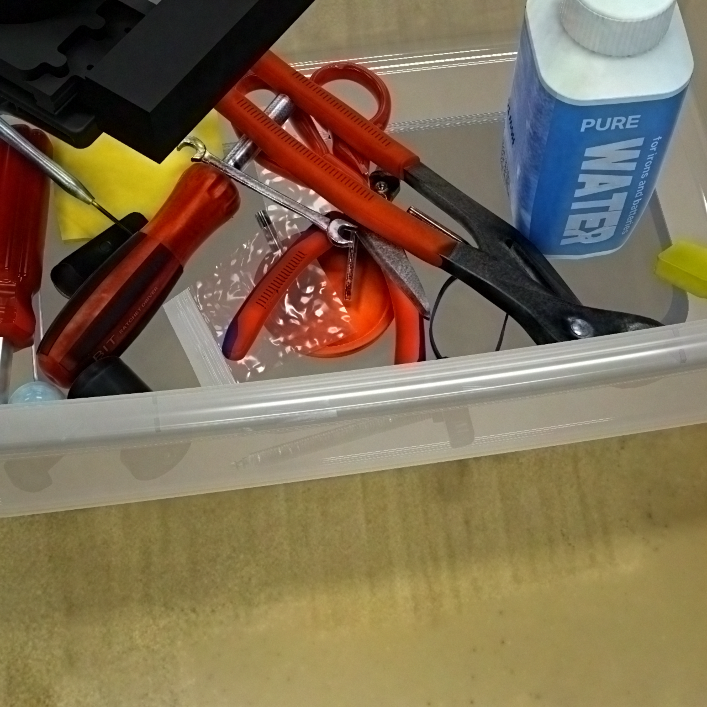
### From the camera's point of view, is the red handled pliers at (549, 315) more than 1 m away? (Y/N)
N

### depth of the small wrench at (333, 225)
0.626 m.

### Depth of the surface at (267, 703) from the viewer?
Maybe 0.558 m.

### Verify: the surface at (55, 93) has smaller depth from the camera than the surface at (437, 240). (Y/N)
Y

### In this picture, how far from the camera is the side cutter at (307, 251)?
Roughly 0.622 m from the viewpoint.

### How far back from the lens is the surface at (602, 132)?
Roughly 0.559 m from the viewpoint.

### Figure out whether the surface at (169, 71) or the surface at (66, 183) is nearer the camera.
The surface at (169, 71) is closer.

